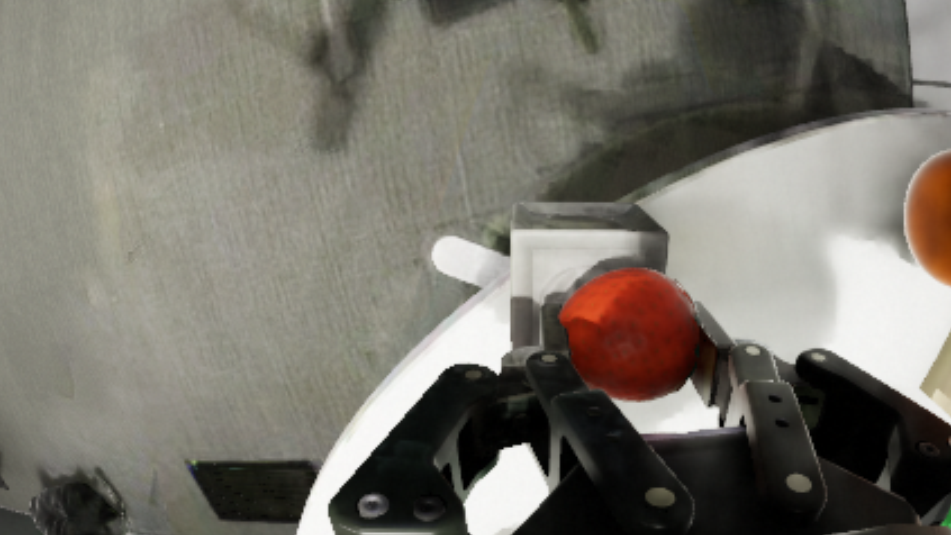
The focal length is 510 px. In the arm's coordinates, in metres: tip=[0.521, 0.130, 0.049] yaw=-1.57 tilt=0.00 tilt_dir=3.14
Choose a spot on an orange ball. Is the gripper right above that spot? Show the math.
Orange ball: at (940, 219)
Spot straight below the gripper: (615, 316)
Gap right in the picture ≈ 0.153 m
Gap up in the picture ≈ 0.041 m
Picture right, in the arm's axes = (cos(yaw), sin(yaw)) = (cos(-1.57), sin(-1.57)) = (0.001, -1.000)
Picture up, in the arm's axes = (-sin(yaw), cos(yaw)) = (1.000, 0.001)
Move = gap right × picture right + gap up × picture up = 0.153 × (0.001, -1.000) + 0.041 × (1.000, 0.001) = (0.041, -0.153) m
Target = tip + move = (0.521, 0.130) + (0.041, -0.153) = (0.562, -0.023) m
Distance to move = √(0.041² + (-0.153)²) = 0.158 m
Lined up (within 0.02 m)? 0.158 ≥ 0.02, so no
